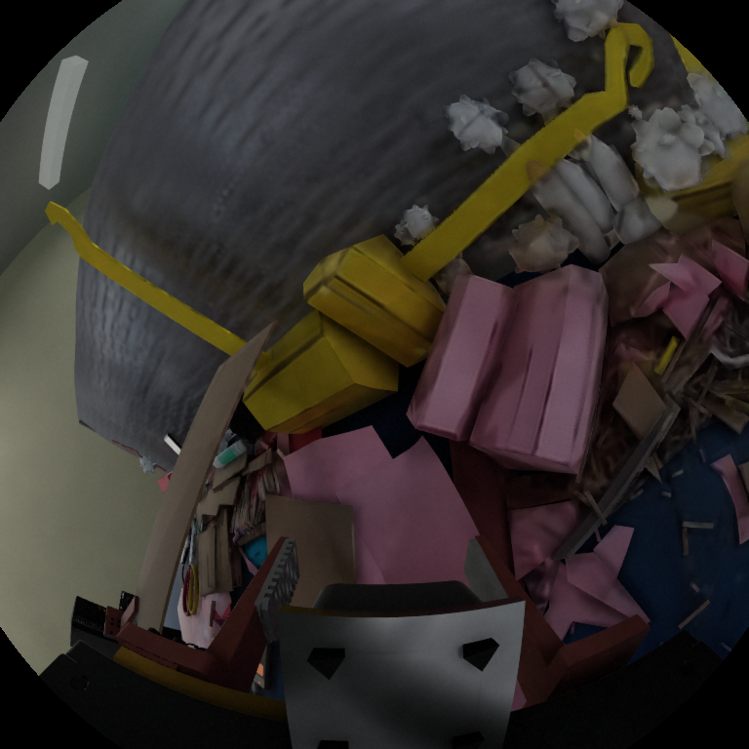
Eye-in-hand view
Lining the jaws up with the long brown cardboard sheet at (163, 541) requires a translation of 0.19 meters to the left and 0.08 meters down.
For alignment with the spot at (620, 465), the direction of travel is right.
The gripper, to aim squarely at the yellow faceted block at (372, 291), must move in the image up.
